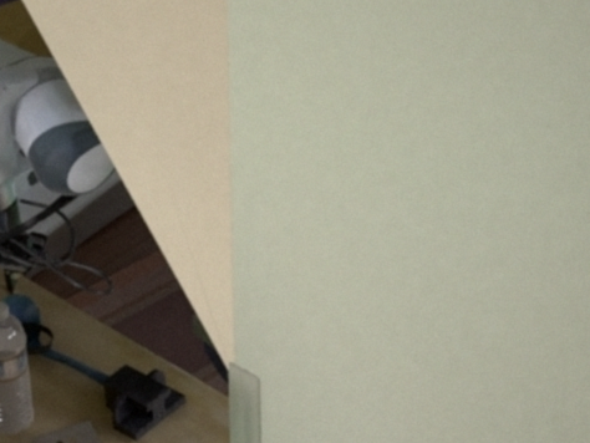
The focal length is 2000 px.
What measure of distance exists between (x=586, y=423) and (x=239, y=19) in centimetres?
31.6

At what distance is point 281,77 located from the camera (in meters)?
1.201

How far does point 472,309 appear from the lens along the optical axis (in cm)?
118.2

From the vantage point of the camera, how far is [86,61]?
1.326m

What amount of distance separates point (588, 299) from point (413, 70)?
16.0 cm

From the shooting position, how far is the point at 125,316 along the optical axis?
14.180 feet

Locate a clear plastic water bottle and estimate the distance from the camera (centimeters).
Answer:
(4, 406), 262.8 centimeters

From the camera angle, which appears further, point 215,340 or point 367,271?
point 215,340

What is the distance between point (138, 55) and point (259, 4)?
0.427 feet

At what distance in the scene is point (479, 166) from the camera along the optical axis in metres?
1.123

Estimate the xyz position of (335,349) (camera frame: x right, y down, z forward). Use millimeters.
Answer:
(26, 82, 1288)

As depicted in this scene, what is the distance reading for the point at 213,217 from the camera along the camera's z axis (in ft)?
4.300

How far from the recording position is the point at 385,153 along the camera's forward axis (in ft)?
3.840

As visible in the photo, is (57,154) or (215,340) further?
(57,154)

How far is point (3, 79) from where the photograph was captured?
2237mm

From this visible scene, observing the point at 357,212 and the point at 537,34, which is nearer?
the point at 537,34

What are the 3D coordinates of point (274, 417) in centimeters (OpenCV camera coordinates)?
(-1.4, 13.4, 136.9)

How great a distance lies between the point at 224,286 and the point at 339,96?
0.703ft
